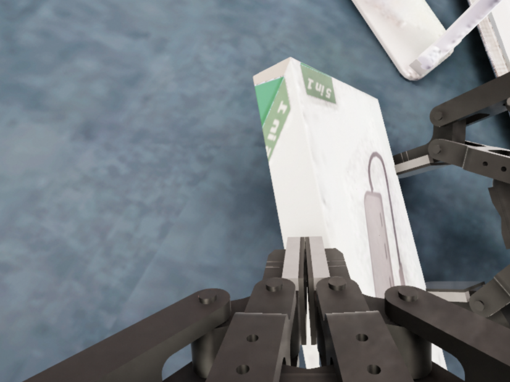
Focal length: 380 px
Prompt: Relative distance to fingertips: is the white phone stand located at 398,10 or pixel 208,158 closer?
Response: Pixel 208,158.

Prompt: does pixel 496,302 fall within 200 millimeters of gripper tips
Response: Yes.

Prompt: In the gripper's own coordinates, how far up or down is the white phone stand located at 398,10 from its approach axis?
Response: Up by 130 millimeters.

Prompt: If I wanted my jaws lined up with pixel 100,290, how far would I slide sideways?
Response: Left by 109 millimeters.

